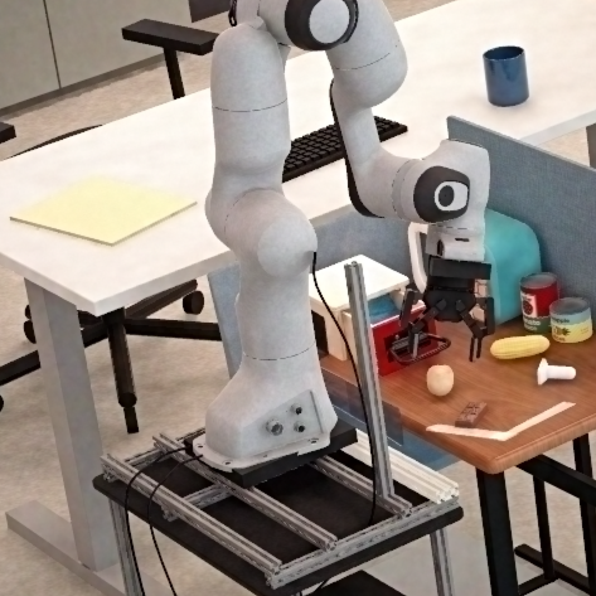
Q: distance between pixel (465, 290) and the pineapple can near (573, 314)? Report lengths in m. Digits only.
Answer:
0.21
between the yellow corn near (531, 343) and pixel (71, 187) which is further from camera
Answer:
pixel (71, 187)
Camera-to-pineapple can near (573, 314) range? Report lengths in m. Digits only.
Answer:
4.51
What's the distance from my viewpoint to the blue mug near (515, 87)? Report lengths in m. Digits only.
Answer:
5.36
What depth would a depth sensor at the camera report for pixel (465, 290)? Report lengths in m. Digits only.
Answer:
4.40
Judging from the image, how far is the yellow corn near (531, 343) from the potato near (435, 378)? Report lengths in m. Digits only.
Answer:
0.19
